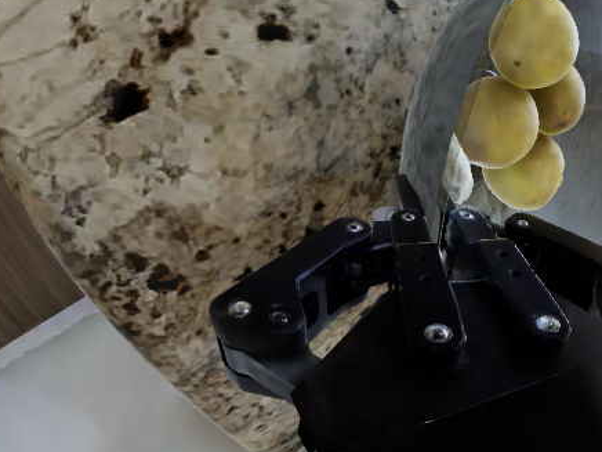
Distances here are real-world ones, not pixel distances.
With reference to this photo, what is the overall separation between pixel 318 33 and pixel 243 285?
14.4 cm

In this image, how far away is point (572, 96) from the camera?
0.202 m

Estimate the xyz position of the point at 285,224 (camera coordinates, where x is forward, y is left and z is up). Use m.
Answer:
(0.224, 0.009, 0.001)

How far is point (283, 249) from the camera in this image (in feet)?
0.757

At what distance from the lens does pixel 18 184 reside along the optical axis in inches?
5.83

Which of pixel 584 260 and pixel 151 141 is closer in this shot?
pixel 584 260

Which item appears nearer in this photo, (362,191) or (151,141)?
(151,141)

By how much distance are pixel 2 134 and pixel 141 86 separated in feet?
0.229

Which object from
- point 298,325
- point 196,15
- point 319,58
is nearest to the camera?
point 298,325

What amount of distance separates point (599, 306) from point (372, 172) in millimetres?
168

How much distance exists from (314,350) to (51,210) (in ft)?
0.661

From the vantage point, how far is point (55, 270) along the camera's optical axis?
3.378 feet

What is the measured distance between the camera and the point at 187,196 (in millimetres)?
190

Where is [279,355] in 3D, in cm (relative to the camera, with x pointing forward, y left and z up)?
(8.7, 0.5, -3.0)

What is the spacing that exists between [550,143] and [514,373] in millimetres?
228

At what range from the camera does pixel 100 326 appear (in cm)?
99.5

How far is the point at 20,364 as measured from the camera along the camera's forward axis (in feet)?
3.144

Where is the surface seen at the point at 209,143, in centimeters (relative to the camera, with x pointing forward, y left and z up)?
(18.3, 4.5, 3.9)

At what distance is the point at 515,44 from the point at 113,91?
0.210 meters

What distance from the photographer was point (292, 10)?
0.564ft

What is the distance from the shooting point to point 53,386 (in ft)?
2.794

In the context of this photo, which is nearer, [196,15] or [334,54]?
[196,15]

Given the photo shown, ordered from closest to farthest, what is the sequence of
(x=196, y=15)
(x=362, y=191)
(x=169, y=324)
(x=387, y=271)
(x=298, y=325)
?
(x=298, y=325) < (x=387, y=271) < (x=196, y=15) < (x=169, y=324) < (x=362, y=191)
